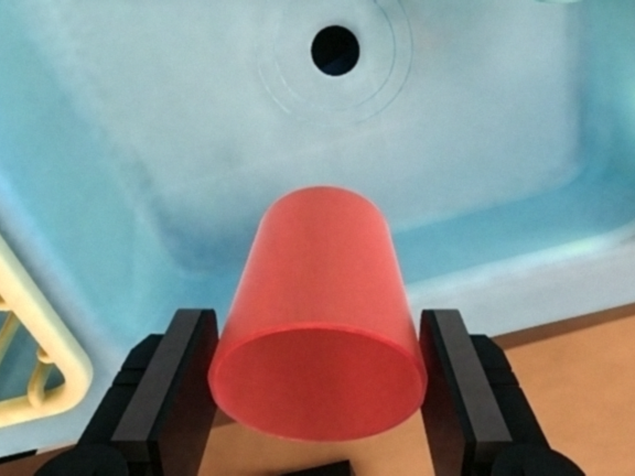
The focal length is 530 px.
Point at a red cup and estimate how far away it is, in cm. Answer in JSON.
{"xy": [305, 283], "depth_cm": 9.8}
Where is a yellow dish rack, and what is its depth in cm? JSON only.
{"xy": [68, 355], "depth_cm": 18.2}
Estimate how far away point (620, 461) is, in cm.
44.4
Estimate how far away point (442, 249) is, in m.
0.21
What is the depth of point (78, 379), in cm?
18.7
